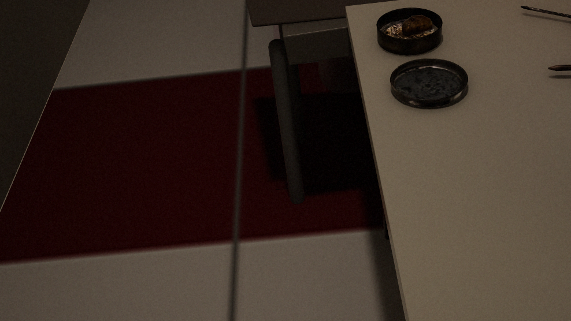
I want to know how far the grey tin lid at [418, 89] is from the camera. Roughly 65.3 centimeters
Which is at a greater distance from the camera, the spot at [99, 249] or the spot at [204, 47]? The spot at [204, 47]
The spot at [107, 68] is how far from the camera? Roughly 140.5 centimeters
